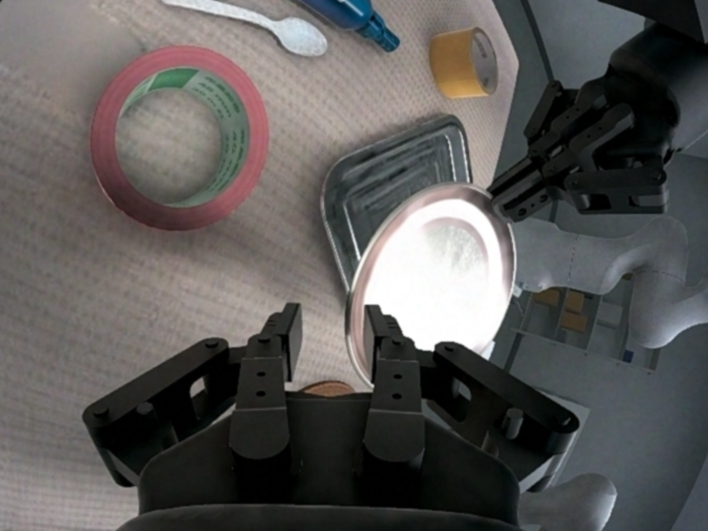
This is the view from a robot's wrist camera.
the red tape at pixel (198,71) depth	14 centimeters.
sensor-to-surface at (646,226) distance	44 centimeters.
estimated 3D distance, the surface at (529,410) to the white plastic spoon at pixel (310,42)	28 centimeters.
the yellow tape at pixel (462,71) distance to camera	32 centimeters.
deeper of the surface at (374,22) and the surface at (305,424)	The surface at (374,22).
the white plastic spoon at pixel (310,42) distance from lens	22 centimeters.
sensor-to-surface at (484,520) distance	3 centimeters.
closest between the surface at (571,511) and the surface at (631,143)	The surface at (631,143).
